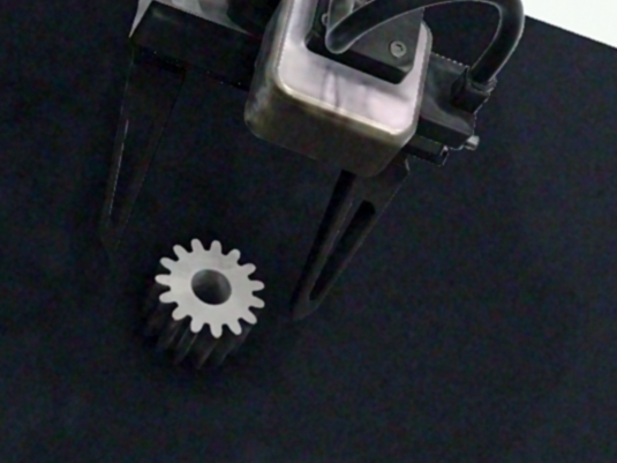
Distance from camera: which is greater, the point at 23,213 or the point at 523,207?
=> The point at 523,207
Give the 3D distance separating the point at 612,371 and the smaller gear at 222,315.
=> 186 mm
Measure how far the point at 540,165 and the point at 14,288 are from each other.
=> 258 mm
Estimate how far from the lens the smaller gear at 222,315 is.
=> 487 mm
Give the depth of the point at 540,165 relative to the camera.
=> 625 mm
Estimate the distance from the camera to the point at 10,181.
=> 518 mm
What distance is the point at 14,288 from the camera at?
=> 493 mm
